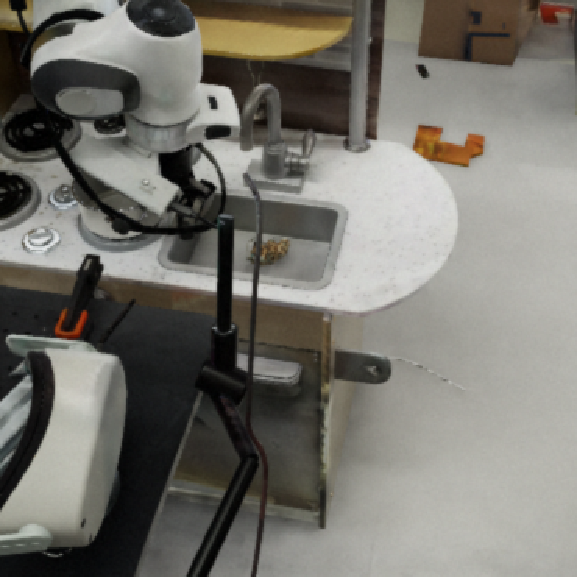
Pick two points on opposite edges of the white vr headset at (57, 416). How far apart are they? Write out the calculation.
Physical size ≈ 19.3 cm
Edge pixels: (14, 553), (82, 341)
Size in pixels = √((82 − 14)² + (553 − 341)²) = 223 px
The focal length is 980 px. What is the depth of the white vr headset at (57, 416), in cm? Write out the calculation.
Distance = focal length × physical size ÷ size in pixels = 980 × 19.3 ÷ 223 = 84.8 cm
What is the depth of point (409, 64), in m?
2.817
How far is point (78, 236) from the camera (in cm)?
142.7
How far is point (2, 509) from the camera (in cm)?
80.3
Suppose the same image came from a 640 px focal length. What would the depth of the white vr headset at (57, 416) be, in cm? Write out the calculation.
Distance = focal length × physical size ÷ size in pixels = 640 × 19.3 ÷ 223 = 55.4 cm
